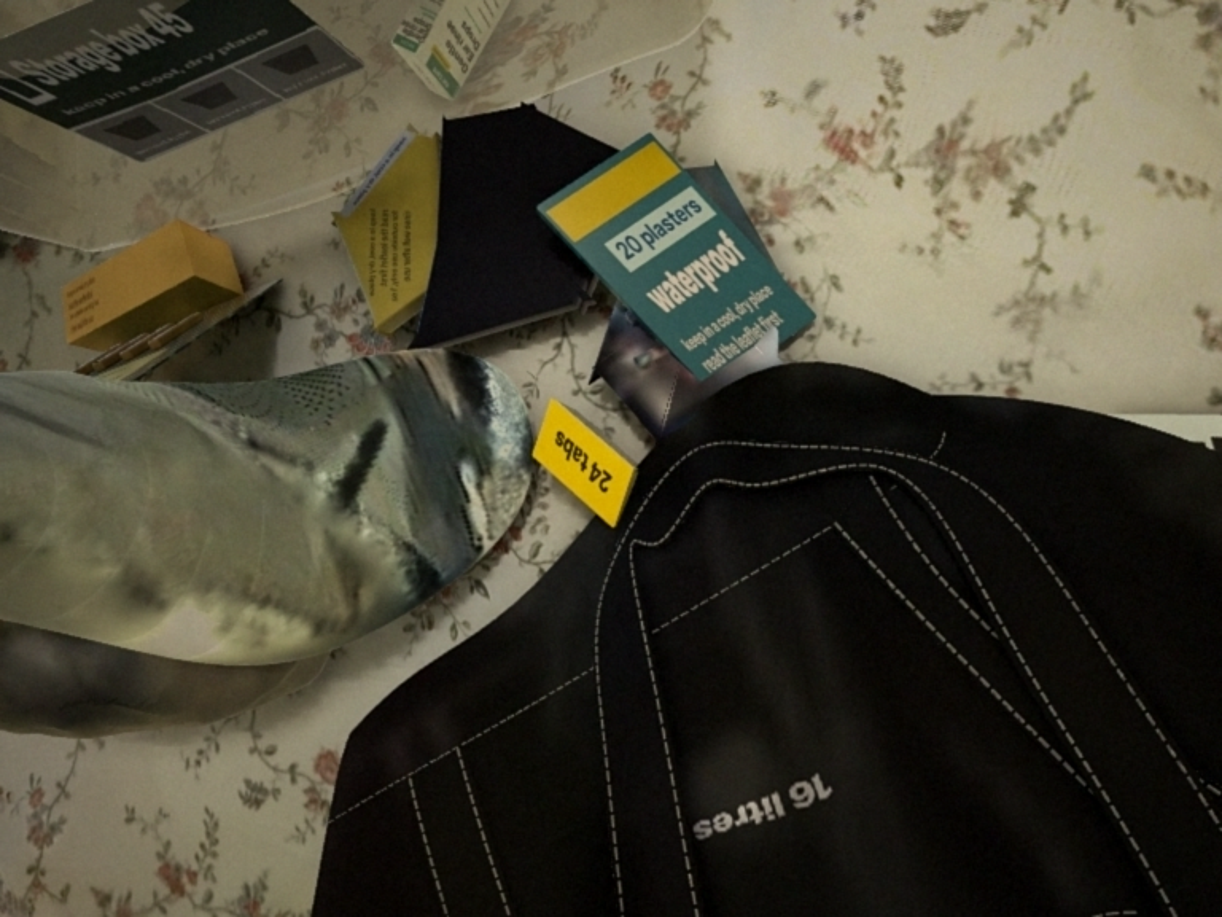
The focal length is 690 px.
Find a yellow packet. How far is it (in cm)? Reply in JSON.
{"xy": [396, 196], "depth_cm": 44.2}
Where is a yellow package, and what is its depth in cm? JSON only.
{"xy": [562, 452], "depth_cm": 37.5}
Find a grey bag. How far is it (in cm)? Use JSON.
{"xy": [218, 593], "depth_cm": 30.8}
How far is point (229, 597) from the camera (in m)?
0.313
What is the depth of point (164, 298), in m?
0.472
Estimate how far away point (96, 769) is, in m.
0.485
